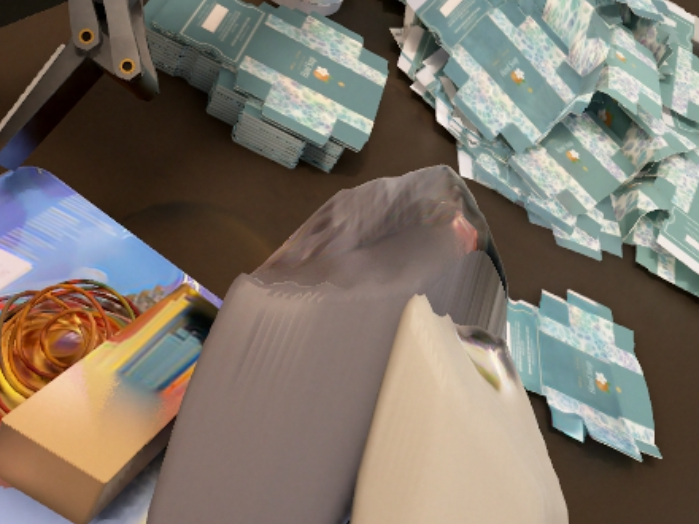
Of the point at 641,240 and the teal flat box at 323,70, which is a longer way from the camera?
The point at 641,240.

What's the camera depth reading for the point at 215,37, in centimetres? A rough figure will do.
About 54 centimeters.

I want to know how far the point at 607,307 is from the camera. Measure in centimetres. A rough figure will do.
About 60 centimeters.

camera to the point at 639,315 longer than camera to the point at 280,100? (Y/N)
Y.

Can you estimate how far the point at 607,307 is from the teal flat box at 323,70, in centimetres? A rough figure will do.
About 27 centimeters.

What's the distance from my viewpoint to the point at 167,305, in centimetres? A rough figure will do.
About 30 centimeters.

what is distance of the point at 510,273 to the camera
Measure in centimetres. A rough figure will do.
About 57 centimeters.

